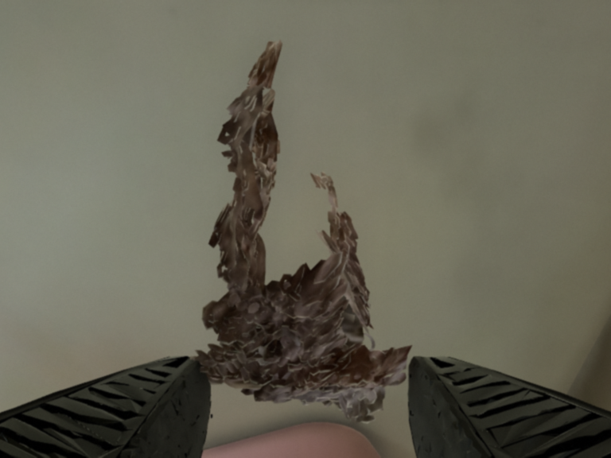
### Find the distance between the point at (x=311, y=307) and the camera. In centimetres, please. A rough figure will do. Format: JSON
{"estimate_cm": 8}

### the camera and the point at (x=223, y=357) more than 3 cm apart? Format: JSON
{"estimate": true}

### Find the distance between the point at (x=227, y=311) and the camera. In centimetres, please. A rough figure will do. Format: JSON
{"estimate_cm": 8}

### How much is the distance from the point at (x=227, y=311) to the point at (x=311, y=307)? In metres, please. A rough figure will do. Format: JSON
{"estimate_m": 0.01}

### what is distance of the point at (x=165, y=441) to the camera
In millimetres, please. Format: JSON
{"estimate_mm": 69}

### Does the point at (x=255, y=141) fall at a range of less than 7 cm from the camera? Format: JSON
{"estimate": false}

